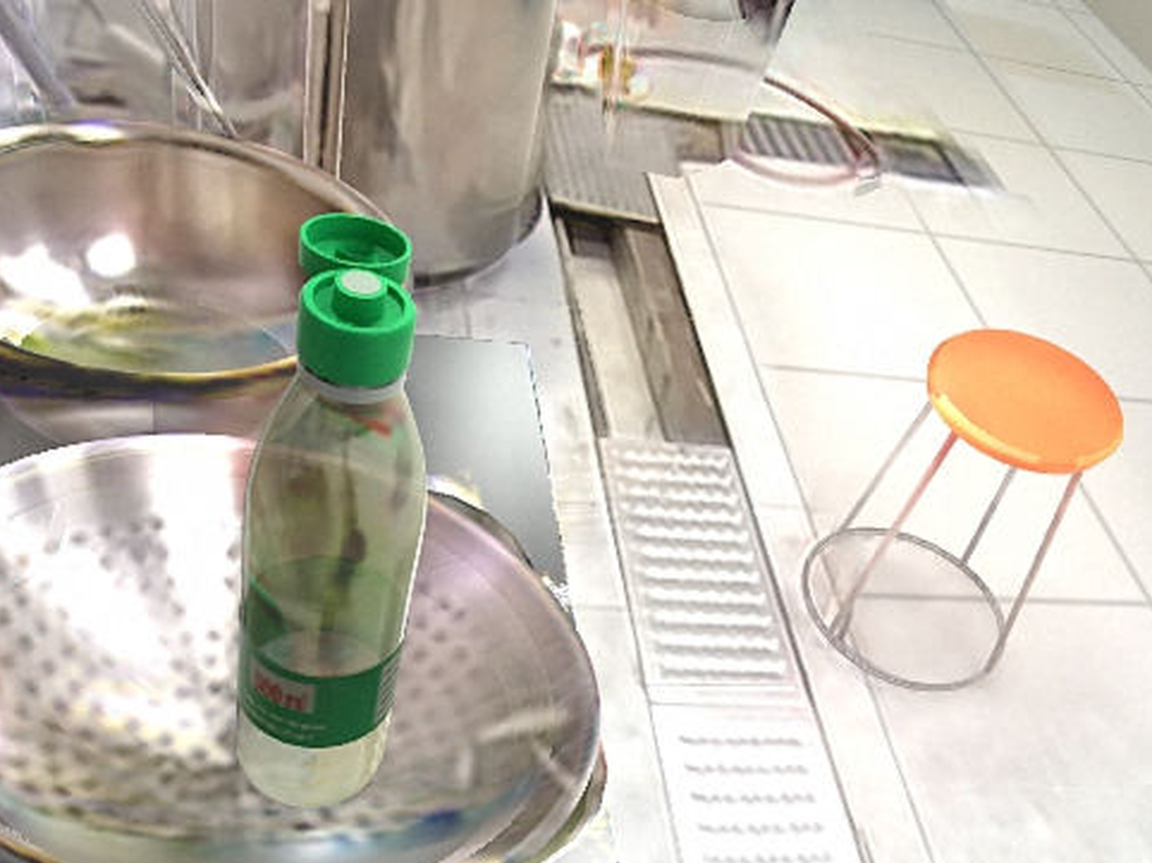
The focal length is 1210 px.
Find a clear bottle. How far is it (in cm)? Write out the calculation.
Location: (347, 629)
Edges: (244, 505), (424, 516)
Apparent size = sqrt((424 - 244)^2 + (516 - 505)^2) = 180 px
True size ≈ 5.8 cm
Depth = focal length * true size / apparent size = 1210 * 5.8 / 180 = 39.0 cm
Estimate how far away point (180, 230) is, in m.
0.764
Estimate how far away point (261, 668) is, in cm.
44.2
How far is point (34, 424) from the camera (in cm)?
65.2
